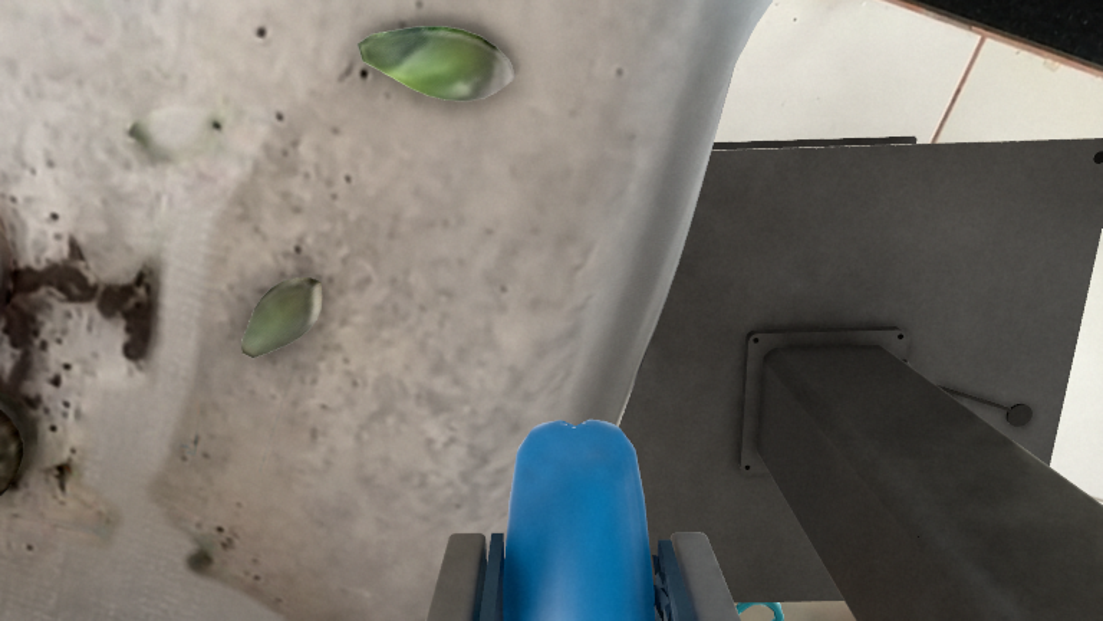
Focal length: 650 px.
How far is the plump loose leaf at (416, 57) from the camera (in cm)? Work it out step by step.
Physical span: about 3.8 cm
Endpoints: (357, 47), (515, 75)
Span in pixels = sqrt((515 - 357)^2 + (75 - 47)^2) = 160 px
Depth = focal length * physical span / span in pixels = 650 * 3.8 / 160 = 15.4 cm
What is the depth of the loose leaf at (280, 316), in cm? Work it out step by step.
Physical span: about 1.5 cm
Endpoints: (261, 297), (301, 337)
Span in pixels = sqrt((301 - 261)^2 + (337 - 297)^2) = 57 px
Depth = focal length * physical span / span in pixels = 650 * 1.5 / 57 = 17.1 cm
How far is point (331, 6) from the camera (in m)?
0.154
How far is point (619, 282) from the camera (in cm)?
18.4
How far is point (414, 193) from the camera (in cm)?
16.8
